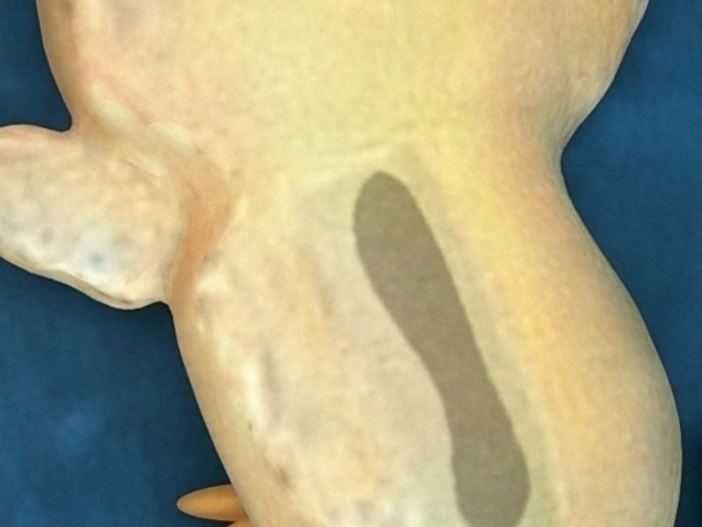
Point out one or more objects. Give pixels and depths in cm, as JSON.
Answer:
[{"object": "yellow plush toy", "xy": [413, 129], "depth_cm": 55.1}]

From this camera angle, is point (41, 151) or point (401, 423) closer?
point (401, 423)

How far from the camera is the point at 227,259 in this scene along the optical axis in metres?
0.548

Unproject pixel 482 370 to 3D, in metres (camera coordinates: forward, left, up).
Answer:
(0.538, -0.023, -0.019)

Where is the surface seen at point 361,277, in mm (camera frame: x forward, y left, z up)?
(542, -2, -3)

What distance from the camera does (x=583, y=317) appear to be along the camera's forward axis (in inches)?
21.66

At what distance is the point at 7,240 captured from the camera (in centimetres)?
57.0

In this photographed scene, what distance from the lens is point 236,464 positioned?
557 millimetres

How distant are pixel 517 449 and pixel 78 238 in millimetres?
93

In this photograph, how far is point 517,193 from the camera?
556 mm

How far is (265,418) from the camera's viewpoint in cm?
54.5

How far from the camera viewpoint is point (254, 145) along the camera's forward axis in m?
0.549

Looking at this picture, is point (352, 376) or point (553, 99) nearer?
point (352, 376)

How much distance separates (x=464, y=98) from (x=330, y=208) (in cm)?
3.3

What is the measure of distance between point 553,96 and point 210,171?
6.9cm

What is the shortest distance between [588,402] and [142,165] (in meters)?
0.095

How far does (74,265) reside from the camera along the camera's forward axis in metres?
0.566
